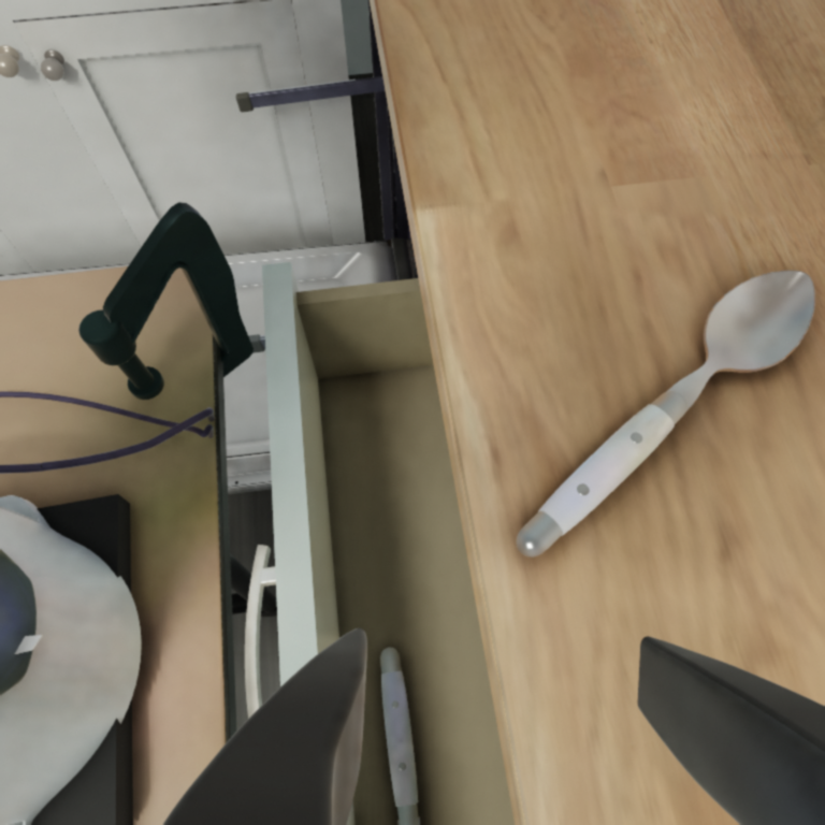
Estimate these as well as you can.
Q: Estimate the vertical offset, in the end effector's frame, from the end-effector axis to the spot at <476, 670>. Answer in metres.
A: Move the gripper 0.106 m down.
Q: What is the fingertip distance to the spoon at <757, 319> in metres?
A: Something like 0.208 m.
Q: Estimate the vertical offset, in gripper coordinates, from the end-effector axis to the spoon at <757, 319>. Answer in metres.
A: It's 0.096 m up.
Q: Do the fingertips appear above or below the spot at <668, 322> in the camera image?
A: In the camera image, the fingertips are below the spot at <668, 322>.
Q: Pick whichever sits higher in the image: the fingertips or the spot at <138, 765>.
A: The fingertips are higher in the image.
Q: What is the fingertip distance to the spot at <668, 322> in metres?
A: Something like 0.192 m.
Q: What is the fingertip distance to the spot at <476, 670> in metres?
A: Something like 0.283 m.
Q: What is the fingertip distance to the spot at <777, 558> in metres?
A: Something like 0.146 m.
